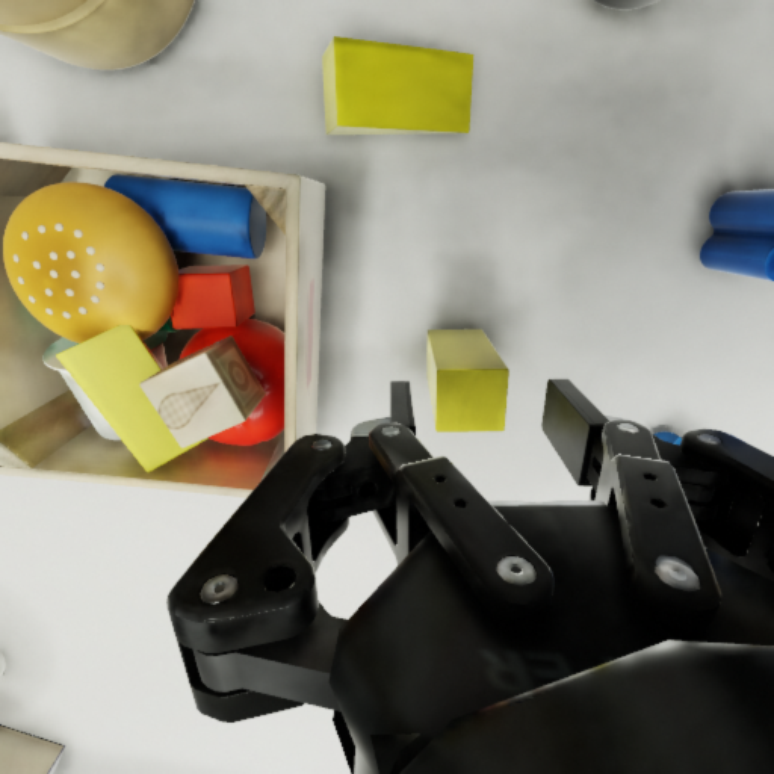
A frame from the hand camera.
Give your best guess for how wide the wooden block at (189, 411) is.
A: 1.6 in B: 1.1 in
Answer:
A
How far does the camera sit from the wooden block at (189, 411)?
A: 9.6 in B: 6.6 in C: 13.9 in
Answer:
B
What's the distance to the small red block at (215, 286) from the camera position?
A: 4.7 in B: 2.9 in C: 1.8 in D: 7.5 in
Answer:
D
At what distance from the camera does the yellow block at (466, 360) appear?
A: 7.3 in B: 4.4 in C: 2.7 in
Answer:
A
